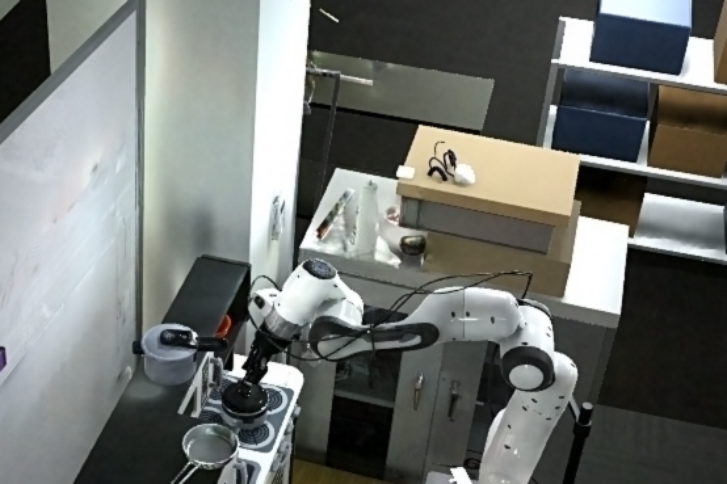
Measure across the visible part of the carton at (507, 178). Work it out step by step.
True span ≈ 46.7 cm
Edges: (406, 160), (574, 191)
Span in the image = √((574 − 406)² + (191 − 160)²) = 171 px
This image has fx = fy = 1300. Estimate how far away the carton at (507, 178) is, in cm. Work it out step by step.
Distance = focal length × true span / span in the image = 1300 × 46.7 / 171 = 355.0 cm
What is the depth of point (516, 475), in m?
2.798
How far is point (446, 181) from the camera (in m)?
3.551
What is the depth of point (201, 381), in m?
3.088
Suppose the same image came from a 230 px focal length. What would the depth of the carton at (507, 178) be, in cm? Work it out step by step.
Distance = focal length × true span / span in the image = 230 × 46.7 / 171 = 62.8 cm
